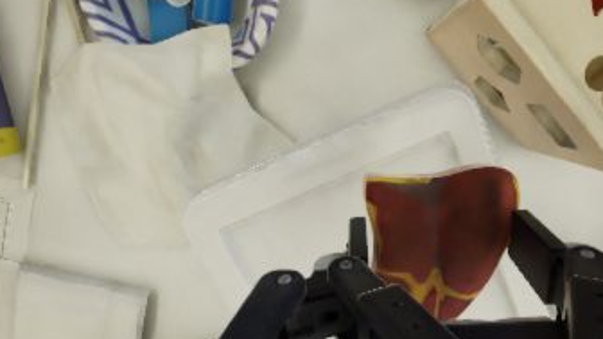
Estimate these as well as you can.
Which is nearer to us in this shot, the wooden shape sorter box at x=559, y=104 or the spot at x=354, y=45?
the wooden shape sorter box at x=559, y=104
Which is nearer to us in this shot, the spot at x=460, y=199 or the spot at x=250, y=255?
the spot at x=460, y=199
Which is nearer to us in this shot, the spot at x=257, y=314 or the spot at x=160, y=135?
the spot at x=257, y=314
Which is nearer to us in this shot, the spot at x=429, y=323 or the spot at x=424, y=121?
the spot at x=429, y=323
